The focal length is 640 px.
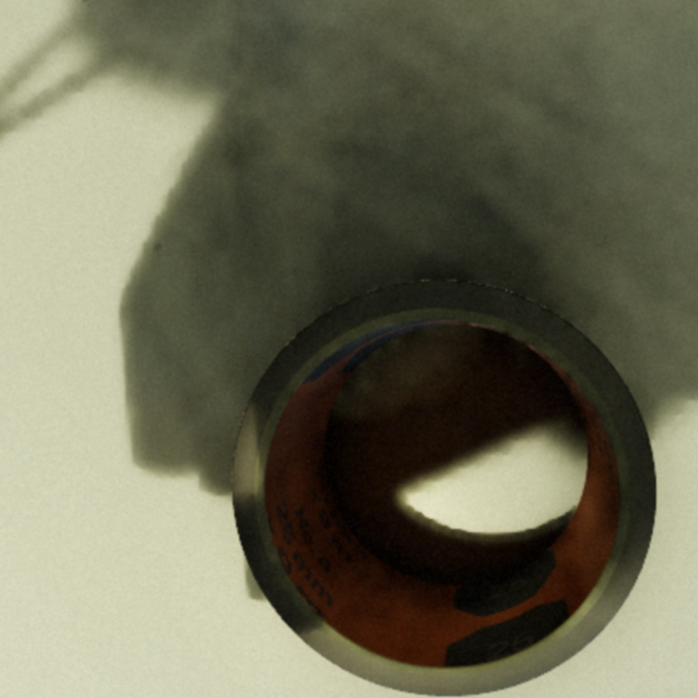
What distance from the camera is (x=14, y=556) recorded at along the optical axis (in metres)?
0.109

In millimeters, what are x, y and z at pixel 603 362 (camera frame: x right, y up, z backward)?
(25, -1, -60)

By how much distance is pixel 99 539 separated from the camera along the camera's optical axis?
0.104 metres

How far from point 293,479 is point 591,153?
0.198 feet

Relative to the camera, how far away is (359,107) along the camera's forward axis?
0.092 meters

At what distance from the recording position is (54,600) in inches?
4.22

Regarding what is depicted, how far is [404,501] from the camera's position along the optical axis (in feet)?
0.300

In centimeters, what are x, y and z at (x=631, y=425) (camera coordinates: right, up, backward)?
(2.8, -0.7, -5.9)

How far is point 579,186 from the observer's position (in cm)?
8.5

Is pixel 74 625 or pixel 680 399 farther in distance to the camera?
pixel 74 625

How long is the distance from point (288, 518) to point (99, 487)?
0.150 ft

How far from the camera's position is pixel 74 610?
0.106 meters

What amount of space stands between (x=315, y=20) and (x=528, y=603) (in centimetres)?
9.0

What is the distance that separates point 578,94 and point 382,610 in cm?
7.6

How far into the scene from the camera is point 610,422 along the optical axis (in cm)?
6.0

